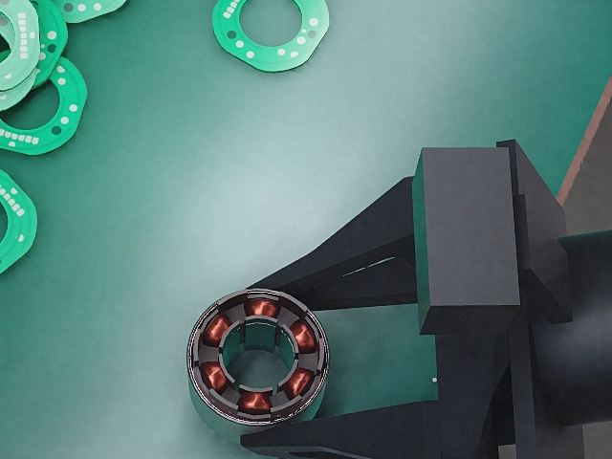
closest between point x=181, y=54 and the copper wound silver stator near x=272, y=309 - the copper wound silver stator near x=272, y=309
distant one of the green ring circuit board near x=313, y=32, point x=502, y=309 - the green ring circuit board near x=313, y=32
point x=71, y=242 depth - 551 millimetres
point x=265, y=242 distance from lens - 556 millimetres
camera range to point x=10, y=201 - 551 millimetres
